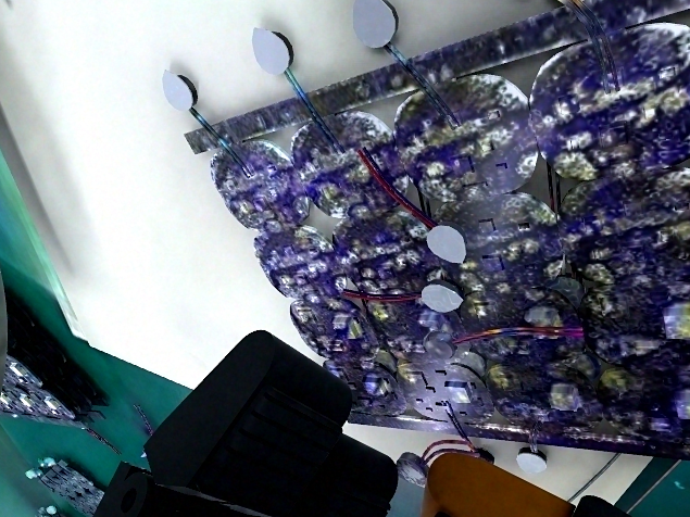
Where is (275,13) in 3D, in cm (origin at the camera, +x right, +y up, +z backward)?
(-1.4, 4.8, -10.0)

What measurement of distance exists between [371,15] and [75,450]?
14.25 inches

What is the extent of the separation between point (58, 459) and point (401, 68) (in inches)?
16.14

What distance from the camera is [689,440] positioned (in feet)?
0.382

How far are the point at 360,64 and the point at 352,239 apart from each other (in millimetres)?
41

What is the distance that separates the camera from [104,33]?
0.397 ft

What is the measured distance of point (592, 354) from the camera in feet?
0.382

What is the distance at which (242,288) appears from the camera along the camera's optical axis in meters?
0.158

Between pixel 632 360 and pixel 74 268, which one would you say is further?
pixel 74 268

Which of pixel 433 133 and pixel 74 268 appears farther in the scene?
pixel 74 268

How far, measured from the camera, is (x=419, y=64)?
9.1 centimetres

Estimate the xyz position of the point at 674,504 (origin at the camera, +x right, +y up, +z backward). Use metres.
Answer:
(0.398, -0.297, -0.623)

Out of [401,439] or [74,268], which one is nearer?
[401,439]

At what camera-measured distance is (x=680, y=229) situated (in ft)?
0.294

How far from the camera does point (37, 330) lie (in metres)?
0.244

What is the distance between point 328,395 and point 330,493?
0.022 m

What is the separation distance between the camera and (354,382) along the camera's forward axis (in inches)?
6.20
